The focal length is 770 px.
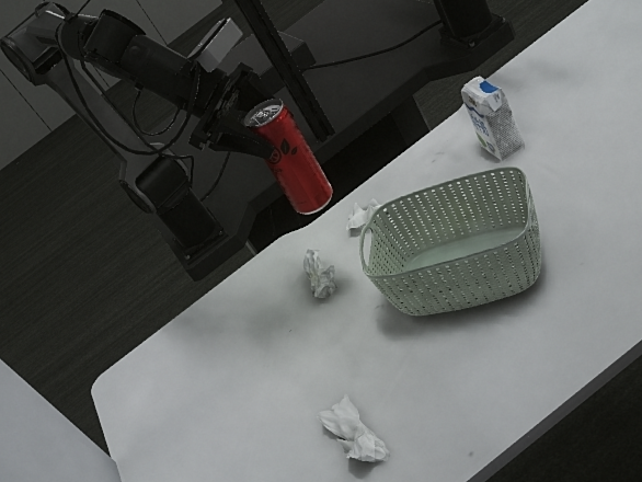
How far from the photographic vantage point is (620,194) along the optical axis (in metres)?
0.972

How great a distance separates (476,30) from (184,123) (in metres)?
0.655

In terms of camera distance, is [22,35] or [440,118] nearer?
[22,35]

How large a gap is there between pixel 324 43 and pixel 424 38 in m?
0.295

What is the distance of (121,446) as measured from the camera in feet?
3.520

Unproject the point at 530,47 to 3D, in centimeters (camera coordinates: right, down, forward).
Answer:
(35.3, -32.6, 132.8)

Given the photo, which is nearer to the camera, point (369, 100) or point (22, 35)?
point (22, 35)

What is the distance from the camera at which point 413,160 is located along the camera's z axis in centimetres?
124.8

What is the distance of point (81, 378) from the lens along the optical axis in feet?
8.727

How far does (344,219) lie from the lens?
1220mm

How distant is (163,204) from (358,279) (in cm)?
36.5

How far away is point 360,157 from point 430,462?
0.860 m

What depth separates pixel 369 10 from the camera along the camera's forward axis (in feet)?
5.678

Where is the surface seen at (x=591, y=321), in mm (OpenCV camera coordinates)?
(294, 88, 850)

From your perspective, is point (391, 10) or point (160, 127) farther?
point (160, 127)

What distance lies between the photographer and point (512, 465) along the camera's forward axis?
163.3 centimetres

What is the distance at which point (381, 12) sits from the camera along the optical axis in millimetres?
1689
